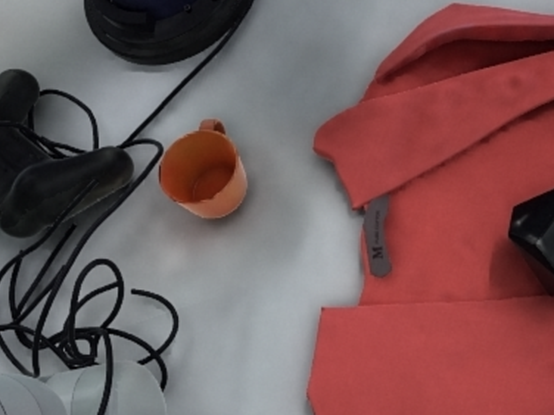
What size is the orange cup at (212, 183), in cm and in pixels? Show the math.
Real size ~ 6.5 cm
Edges: (178, 138), (232, 210)
Size in the image = sqrt((232 - 178)**2 + (210 - 138)**2) = 90 px
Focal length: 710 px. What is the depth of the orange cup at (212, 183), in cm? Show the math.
Depth = focal length * real size / size in the image = 710 * 6.5 / 90 = 51.3 cm
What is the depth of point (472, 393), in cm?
43.7
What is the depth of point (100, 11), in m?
0.576
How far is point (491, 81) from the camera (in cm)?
48.4
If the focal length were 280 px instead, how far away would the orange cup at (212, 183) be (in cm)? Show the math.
Depth = focal length * real size / size in the image = 280 * 6.5 / 90 = 20.2 cm
